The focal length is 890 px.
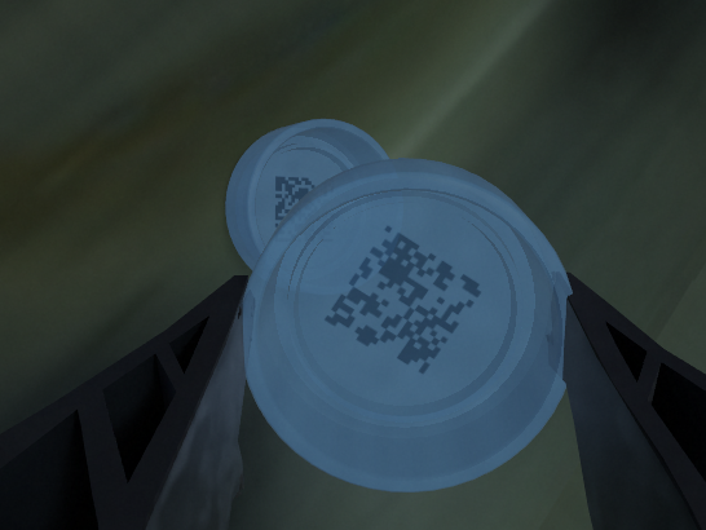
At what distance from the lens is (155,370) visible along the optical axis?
0.247 ft

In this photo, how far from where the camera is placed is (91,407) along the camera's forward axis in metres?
0.07

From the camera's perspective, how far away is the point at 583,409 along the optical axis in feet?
0.26

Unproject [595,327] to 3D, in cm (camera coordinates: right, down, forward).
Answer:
(2.2, 0.6, 7.9)

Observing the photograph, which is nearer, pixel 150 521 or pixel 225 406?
pixel 150 521

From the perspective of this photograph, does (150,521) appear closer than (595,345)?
Yes

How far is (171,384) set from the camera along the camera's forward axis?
70 mm

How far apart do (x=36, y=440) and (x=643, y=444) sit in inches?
1.67

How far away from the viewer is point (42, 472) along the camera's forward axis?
0.06 meters

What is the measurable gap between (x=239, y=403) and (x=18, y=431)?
0.02 metres

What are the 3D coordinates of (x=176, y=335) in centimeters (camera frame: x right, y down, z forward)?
(-1.5, 0.6, 7.8)

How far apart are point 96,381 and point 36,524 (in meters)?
0.01

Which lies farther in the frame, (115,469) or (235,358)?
(235,358)

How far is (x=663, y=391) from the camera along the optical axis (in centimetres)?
7.4

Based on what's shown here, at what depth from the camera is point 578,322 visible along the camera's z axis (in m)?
0.08

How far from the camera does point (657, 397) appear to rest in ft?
0.25

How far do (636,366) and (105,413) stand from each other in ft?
0.14

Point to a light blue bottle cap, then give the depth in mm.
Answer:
(429, 263), 95 mm
